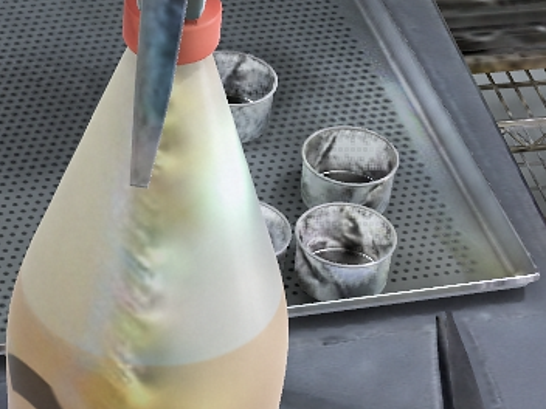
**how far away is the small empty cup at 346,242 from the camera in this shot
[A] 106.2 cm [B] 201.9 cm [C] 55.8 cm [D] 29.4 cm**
A

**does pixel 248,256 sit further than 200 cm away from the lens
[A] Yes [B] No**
B

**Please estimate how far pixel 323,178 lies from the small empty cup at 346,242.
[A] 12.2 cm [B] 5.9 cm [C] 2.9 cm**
C

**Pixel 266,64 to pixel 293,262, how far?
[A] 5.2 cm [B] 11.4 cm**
B

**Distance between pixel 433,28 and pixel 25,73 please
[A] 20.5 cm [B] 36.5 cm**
A

